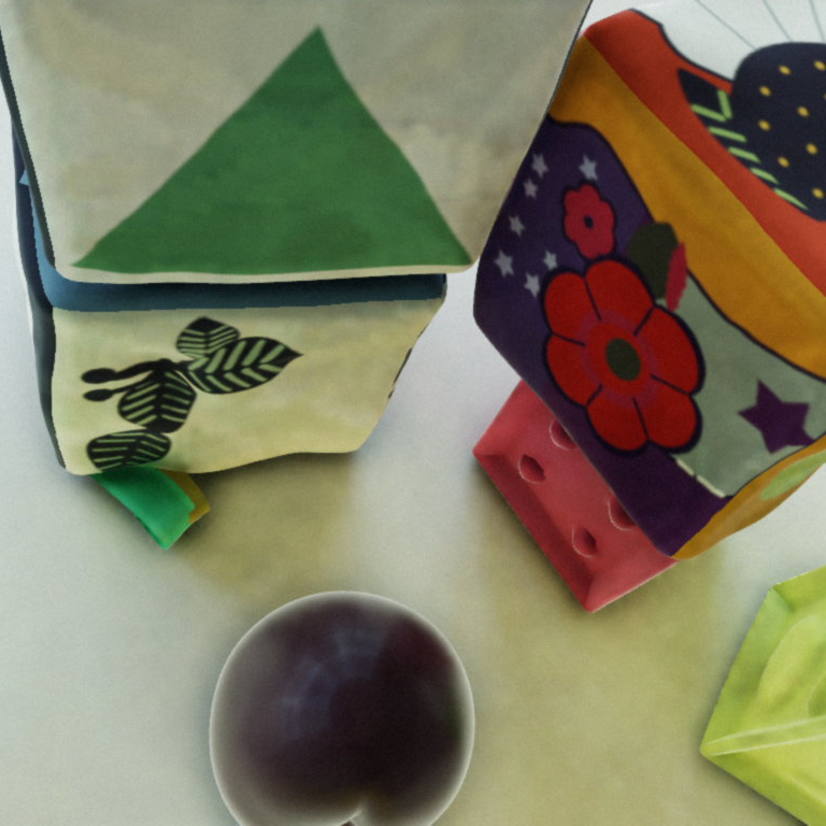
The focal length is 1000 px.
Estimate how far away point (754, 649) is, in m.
0.266
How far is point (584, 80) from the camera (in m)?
0.163
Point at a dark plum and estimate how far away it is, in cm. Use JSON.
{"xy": [300, 726], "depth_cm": 18.2}
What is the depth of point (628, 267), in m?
0.173
